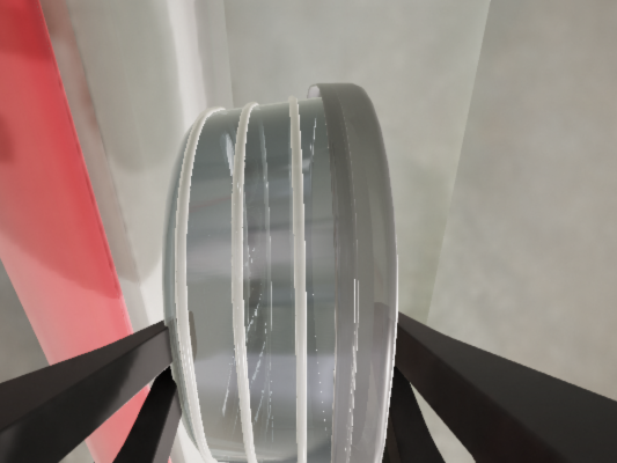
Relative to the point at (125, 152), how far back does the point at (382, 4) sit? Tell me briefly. Around 220 mm deeper.
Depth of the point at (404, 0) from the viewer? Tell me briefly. Looks like 383 mm.
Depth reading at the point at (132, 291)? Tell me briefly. About 179 mm.
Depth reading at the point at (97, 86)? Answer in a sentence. That's 143 mm.
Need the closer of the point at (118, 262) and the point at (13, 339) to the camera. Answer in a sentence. The point at (118, 262) is nearer the lens.
